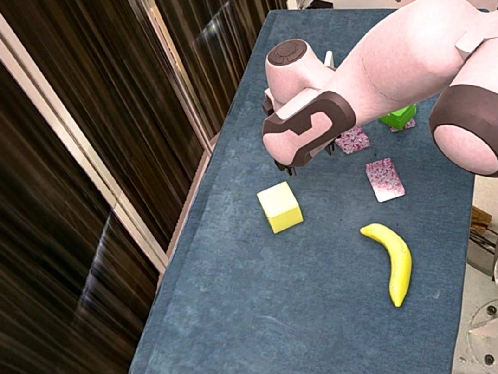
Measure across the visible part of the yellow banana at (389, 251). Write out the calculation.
Physical size: about 14.4 cm
Endpoints: (376, 224), (407, 289)
Apparent size = sqrt((407 - 376)^2 + (289 - 224)^2) = 72 px
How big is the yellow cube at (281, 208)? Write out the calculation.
Physical size: about 9.6 cm
Endpoints: (271, 187), (289, 226)
Apparent size = sqrt((289 - 271)^2 + (226 - 187)^2) = 43 px
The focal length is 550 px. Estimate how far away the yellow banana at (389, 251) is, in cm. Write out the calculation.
Distance from the camera = focal length * physical size / apparent size = 550 * 14.4 / 72 = 110.0 cm
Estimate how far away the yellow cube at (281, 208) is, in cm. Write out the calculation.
Distance from the camera = focal length * physical size / apparent size = 550 * 9.6 / 43 = 122.8 cm
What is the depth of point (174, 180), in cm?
200.5
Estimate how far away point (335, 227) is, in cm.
118.8
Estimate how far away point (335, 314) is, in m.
1.082
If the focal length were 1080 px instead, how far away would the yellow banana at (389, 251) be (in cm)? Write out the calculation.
Distance from the camera = focal length * physical size / apparent size = 1080 * 14.4 / 72 = 216.0 cm
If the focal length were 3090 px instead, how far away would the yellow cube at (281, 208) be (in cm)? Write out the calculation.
Distance from the camera = focal length * physical size / apparent size = 3090 * 9.6 / 43 = 689.9 cm
